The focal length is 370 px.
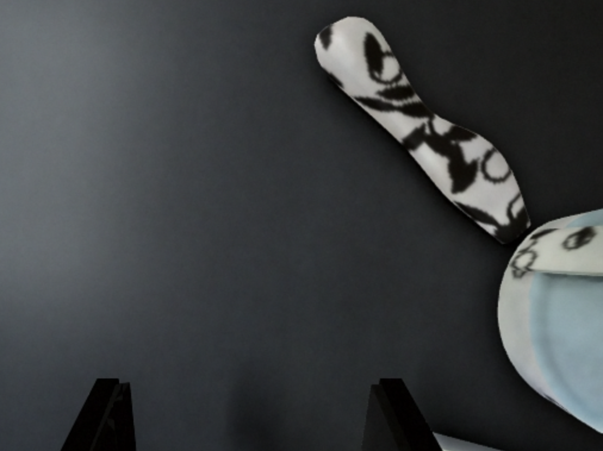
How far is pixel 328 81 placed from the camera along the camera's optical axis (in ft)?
0.64

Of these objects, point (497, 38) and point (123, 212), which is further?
point (497, 38)

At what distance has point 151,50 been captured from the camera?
0.592ft

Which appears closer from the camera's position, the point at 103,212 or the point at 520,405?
the point at 103,212

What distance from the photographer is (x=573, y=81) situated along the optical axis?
0.21 metres

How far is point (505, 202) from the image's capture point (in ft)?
0.63

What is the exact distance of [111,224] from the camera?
171mm

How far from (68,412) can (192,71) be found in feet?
0.58

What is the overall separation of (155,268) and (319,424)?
10.6cm

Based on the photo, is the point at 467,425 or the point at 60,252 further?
the point at 467,425

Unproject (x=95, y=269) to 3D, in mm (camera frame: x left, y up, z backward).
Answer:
(100, -22, -169)

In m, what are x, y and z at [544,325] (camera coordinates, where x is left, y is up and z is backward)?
(-0.092, -0.038, -0.166)

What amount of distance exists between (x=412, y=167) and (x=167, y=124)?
0.12 metres

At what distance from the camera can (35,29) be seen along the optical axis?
0.17m

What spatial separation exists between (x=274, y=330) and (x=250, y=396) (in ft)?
0.11

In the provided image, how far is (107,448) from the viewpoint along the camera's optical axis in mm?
90

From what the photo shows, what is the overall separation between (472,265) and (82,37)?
228 mm

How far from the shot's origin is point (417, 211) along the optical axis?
0.643 feet

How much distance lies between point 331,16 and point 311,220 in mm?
108

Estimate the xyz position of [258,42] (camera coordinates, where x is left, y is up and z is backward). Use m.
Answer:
(0.024, 0.096, -0.190)

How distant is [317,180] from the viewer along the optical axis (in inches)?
7.45
